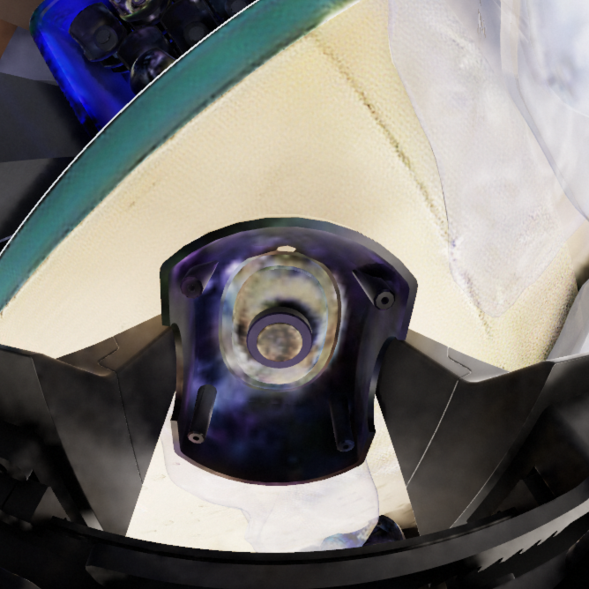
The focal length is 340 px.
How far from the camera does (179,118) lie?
0.14m

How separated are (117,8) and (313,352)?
0.41 m

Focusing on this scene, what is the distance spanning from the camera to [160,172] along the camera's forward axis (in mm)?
141

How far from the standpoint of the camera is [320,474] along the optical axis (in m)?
0.10

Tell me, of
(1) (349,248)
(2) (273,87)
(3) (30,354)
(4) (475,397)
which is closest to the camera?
(3) (30,354)

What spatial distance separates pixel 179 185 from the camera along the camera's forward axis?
0.14 metres

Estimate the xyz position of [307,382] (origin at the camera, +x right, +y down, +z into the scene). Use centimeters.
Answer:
(0.5, 3.2, 12.1)

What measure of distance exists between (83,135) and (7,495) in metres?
0.43

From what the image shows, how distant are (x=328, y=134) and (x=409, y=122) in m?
0.04

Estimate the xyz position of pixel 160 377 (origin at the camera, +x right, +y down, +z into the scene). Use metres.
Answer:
(-0.033, 0.022, 0.081)

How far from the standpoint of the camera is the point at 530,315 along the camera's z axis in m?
0.19

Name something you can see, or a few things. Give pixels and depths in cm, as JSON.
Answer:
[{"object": "black speaker half shell", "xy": [243, 403], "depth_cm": 11.8}, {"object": "clear bag", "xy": [451, 5], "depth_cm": 10.2}]

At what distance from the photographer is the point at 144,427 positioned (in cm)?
7.1

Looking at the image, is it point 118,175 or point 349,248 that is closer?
point 349,248

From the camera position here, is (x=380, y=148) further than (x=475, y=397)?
Yes

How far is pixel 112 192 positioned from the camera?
0.14 metres

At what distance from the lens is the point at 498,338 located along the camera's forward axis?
0.20 metres

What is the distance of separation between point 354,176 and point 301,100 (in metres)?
0.04
